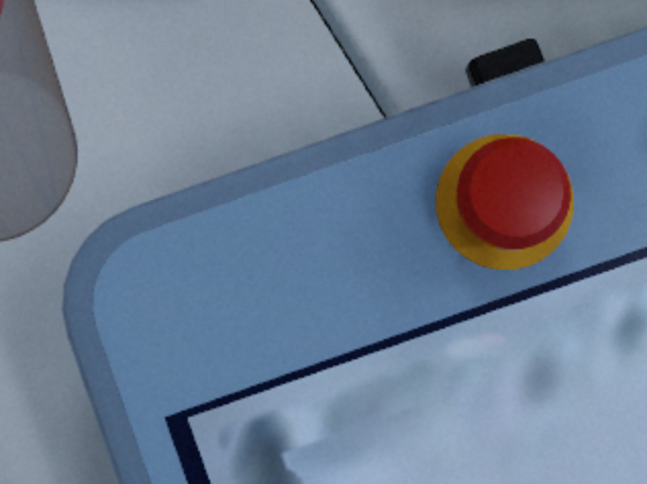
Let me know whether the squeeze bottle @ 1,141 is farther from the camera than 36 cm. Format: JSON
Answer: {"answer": true}
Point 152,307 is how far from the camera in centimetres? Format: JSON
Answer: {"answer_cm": 52.4}
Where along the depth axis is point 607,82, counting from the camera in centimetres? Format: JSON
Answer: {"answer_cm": 54.3}
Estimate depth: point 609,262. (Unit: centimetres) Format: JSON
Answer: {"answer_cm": 53.5}
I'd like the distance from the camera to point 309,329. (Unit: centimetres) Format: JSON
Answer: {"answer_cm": 52.6}
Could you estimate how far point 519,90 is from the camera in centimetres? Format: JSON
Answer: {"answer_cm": 54.2}
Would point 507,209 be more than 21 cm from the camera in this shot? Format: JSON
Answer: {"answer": true}
